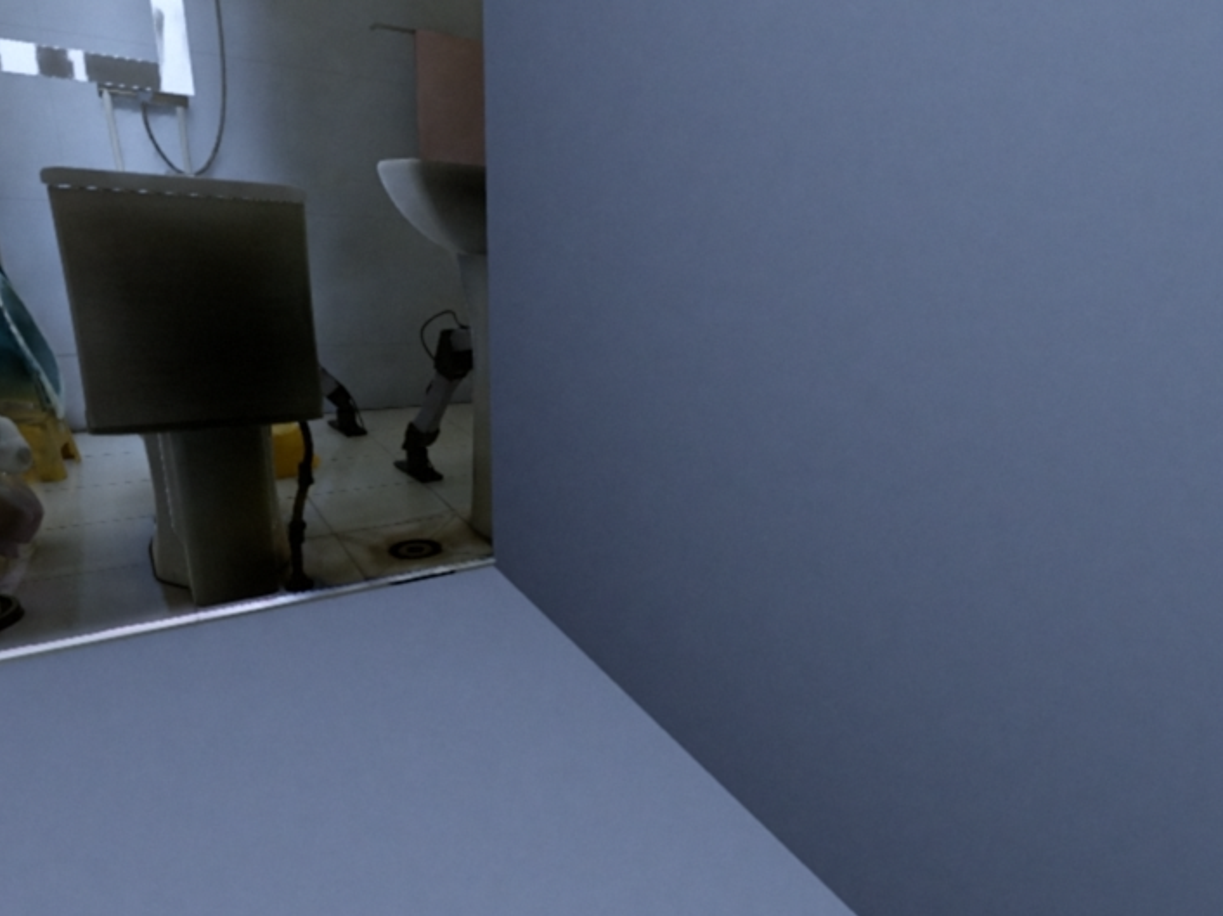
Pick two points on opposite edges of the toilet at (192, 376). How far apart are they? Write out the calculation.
Physical size: about 73.3 cm
Endpoints: (175, 194), (215, 605)
Apparent size = sqrt((215 - 175)^2 + (605 - 194)^2) = 413 px
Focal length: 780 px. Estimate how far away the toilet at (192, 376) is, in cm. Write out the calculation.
Distance from the camera = focal length * physical size / apparent size = 780 * 73.3 / 413 = 138.4 cm
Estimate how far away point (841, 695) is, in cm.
89.4
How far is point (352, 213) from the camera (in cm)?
273.6
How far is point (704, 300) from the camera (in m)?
1.00
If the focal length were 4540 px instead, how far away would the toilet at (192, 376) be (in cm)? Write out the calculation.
Distance from the camera = focal length * physical size / apparent size = 4540 * 73.3 / 413 = 805.8 cm
